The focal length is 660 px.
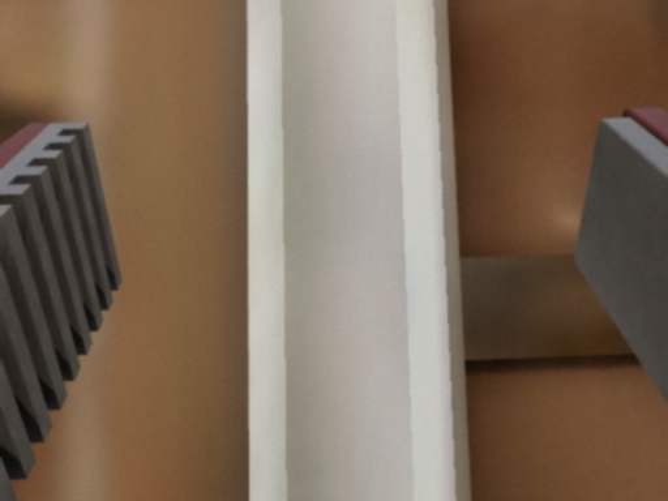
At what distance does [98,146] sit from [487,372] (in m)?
0.083

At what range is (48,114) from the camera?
0.406ft

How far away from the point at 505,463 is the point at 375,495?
47mm

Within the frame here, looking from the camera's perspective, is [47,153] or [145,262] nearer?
[47,153]

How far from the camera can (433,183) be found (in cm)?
8.6

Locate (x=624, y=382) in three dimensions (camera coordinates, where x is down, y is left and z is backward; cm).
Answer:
(2.4, -5.2, -11.8)

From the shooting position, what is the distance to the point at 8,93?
4.90 inches

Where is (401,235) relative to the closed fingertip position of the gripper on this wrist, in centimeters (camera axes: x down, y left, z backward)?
(0.4, -0.7, -0.6)

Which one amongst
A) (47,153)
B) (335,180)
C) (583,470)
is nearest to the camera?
(47,153)

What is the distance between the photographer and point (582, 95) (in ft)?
0.412

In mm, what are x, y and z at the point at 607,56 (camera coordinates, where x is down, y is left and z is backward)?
(-37, -53, -127)

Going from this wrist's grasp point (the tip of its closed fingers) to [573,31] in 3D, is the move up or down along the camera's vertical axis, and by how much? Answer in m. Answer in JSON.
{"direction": "up", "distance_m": 0.036}

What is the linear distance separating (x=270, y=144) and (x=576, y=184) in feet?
0.217

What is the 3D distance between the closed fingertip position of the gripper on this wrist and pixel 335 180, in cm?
0.8

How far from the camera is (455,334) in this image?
0.288 ft

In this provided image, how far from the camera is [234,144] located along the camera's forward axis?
0.123 m

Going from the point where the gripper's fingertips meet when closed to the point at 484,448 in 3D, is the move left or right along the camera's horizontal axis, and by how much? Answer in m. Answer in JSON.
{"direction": "right", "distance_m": 0.025}

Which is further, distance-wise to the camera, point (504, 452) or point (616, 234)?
point (504, 452)

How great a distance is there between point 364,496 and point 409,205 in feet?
0.116

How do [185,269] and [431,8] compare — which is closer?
[431,8]

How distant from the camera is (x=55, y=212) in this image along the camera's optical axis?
0.061m

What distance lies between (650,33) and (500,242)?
0.051m

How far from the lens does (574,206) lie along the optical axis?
0.123m

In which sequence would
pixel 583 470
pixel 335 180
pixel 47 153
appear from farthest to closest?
pixel 583 470, pixel 335 180, pixel 47 153

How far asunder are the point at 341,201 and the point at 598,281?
0.103 feet

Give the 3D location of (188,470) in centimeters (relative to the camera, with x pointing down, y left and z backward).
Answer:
(3.8, 2.5, -11.5)

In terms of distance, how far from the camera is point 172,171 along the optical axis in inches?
4.82
